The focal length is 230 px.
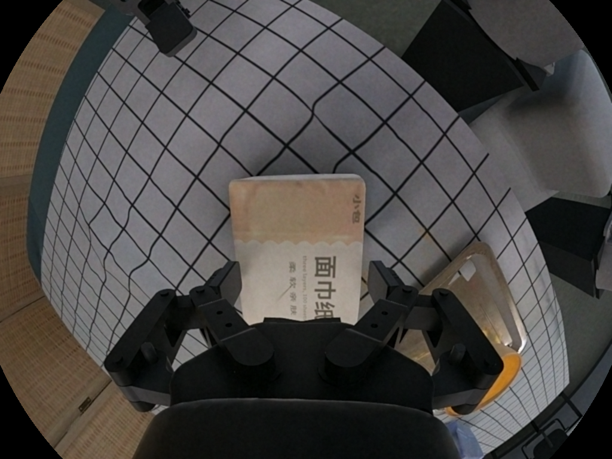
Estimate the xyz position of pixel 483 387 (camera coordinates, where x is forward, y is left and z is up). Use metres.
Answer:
(0.046, -0.058, -0.051)

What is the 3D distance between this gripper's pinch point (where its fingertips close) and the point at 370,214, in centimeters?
7.7

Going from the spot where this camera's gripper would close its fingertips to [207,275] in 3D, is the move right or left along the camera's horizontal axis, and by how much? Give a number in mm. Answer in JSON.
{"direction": "left", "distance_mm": 99}

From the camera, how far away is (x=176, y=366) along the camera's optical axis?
0.255 meters

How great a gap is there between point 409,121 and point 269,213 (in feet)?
0.466

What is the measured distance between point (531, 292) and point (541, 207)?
0.375 meters

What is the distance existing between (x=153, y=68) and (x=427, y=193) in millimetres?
312

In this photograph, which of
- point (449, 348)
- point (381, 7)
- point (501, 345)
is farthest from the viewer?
point (381, 7)

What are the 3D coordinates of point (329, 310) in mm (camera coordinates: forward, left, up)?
(160, -17, -59)

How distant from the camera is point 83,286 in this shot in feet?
0.792

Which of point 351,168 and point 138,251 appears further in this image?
point 138,251

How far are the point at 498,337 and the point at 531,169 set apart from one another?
337 mm

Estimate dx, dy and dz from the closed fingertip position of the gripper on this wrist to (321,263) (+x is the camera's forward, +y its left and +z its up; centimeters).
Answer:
(-0.1, -1.1, 0.5)

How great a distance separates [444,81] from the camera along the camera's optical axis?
0.271m

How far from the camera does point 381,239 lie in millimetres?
194

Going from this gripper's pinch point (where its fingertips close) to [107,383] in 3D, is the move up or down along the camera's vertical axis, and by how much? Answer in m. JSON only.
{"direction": "down", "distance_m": 0.427}

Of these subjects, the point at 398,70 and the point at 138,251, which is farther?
the point at 138,251

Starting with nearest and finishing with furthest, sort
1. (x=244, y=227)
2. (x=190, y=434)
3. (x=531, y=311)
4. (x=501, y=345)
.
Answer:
(x=190, y=434)
(x=244, y=227)
(x=501, y=345)
(x=531, y=311)

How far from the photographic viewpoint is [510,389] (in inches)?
9.63

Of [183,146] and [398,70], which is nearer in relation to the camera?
[398,70]

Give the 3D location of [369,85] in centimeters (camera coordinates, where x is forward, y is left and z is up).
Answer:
(16.7, -5.5, 12.4)

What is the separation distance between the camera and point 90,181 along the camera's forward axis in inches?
7.91

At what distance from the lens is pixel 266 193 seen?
0.474 feet

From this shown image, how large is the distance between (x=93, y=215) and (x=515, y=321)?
56.3 cm

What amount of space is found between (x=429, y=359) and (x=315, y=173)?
25.3 centimetres

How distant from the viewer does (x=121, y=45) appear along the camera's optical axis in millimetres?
160

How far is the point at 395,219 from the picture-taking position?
190 millimetres
